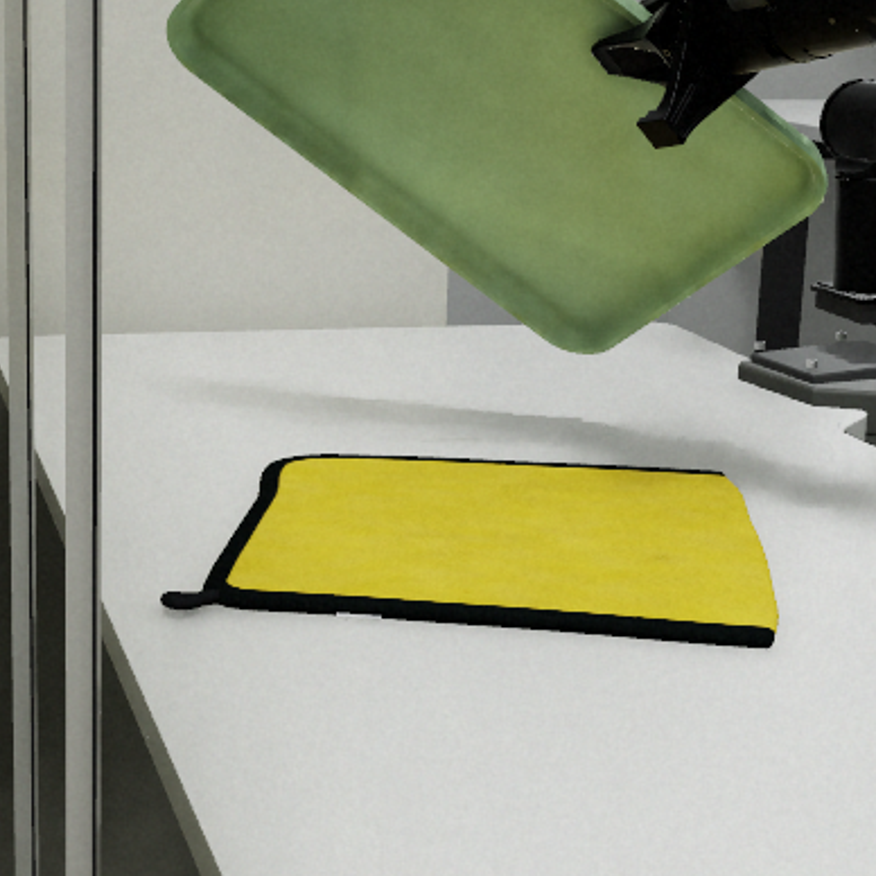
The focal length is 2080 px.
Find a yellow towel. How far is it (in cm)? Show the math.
Position in the image: (671, 554)
Edge pixels: (239, 525), (767, 561)
Size in pixels = sqrt((767 - 239)**2 + (561 - 525)**2) = 529 px
True size ~ 28.1 cm
Depth = focal length * true size / size in pixels = 2080 * 28.1 / 529 = 110.5 cm
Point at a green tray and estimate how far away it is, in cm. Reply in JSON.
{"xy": [518, 143], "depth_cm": 128.0}
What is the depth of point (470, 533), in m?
1.13
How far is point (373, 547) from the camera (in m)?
1.11
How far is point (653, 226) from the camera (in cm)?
128.4
